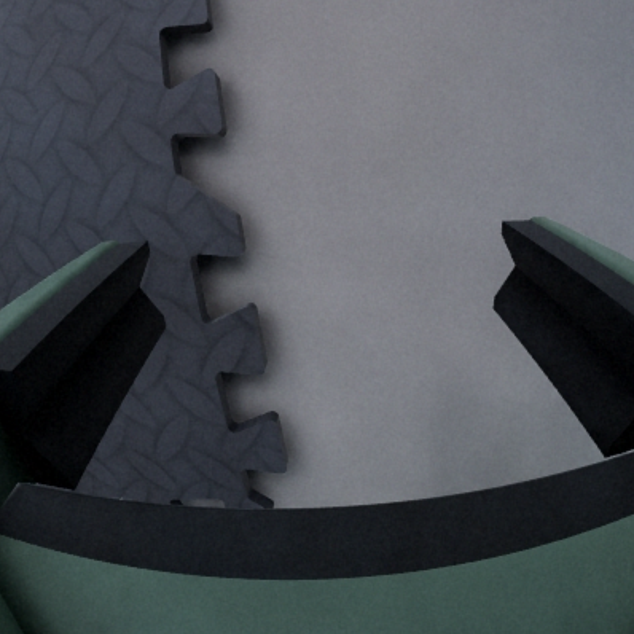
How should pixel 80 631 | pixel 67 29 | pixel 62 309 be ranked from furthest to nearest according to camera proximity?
pixel 67 29, pixel 62 309, pixel 80 631

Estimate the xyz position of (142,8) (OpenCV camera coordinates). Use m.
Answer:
(-0.070, -0.122, 0.122)

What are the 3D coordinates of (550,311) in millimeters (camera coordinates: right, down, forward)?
(45, 0, 71)

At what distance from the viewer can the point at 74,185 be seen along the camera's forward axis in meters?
0.141

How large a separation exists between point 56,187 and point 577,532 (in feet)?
0.606

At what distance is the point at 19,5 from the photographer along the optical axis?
118mm

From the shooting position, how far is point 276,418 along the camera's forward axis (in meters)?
0.167

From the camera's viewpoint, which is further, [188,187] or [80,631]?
[188,187]

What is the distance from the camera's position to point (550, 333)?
0.068 metres

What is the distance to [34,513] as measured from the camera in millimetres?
22

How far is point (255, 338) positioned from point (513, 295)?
0.098 m

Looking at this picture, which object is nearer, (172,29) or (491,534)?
(491,534)

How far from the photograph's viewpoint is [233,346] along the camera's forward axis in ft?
0.509

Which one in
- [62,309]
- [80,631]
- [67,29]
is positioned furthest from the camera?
[67,29]

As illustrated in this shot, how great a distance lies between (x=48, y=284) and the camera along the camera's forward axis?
6.1cm

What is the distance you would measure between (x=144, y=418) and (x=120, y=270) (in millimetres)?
115

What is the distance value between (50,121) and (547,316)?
0.186m

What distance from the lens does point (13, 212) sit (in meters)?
0.143

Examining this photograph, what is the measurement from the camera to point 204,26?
12.7 cm

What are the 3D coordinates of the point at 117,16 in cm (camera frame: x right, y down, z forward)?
(-8.2, -12.1, 12.3)

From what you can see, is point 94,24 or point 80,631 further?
point 94,24

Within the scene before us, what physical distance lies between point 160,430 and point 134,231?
84 mm

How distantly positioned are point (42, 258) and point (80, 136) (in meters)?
0.054
